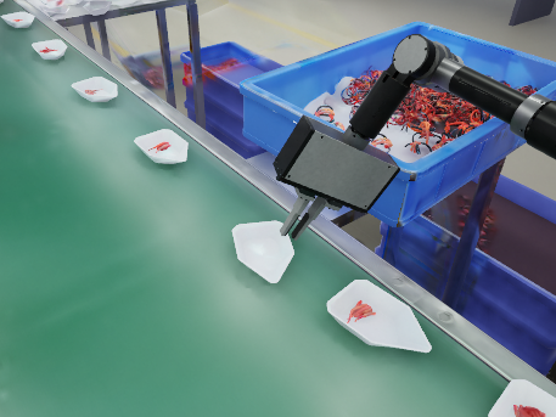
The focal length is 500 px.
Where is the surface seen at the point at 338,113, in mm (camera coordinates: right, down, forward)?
(136, -212, 1124)

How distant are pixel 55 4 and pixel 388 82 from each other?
148.5 centimetres

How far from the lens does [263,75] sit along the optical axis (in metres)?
1.011

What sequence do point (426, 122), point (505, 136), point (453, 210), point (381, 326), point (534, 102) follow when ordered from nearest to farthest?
point (534, 102) → point (381, 326) → point (505, 136) → point (426, 122) → point (453, 210)

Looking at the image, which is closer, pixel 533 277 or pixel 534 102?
pixel 534 102

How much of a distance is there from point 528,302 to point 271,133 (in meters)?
0.842

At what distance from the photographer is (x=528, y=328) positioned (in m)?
1.331

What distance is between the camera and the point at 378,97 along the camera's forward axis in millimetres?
634

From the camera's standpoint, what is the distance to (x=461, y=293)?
4.882 ft

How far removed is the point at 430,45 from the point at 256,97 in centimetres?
41.4

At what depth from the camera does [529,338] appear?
1.355 meters

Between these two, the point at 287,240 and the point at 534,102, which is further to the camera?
the point at 287,240

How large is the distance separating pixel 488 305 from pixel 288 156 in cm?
99.9

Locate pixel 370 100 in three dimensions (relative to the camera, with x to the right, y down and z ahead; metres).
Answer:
(0.117, -0.138, 0.641)

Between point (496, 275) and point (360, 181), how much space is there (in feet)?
2.785

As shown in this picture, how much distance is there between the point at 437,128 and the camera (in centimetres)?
106.8

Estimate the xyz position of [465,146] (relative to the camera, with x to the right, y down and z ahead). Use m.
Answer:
(0.304, -0.101, 0.824)

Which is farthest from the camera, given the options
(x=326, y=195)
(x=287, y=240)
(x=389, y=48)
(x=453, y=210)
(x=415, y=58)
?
(x=453, y=210)

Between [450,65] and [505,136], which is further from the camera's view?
[505,136]

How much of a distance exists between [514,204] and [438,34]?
2.278 feet

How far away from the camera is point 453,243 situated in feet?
4.692

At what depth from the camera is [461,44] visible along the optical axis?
48.47 inches

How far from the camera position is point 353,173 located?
68.6 cm
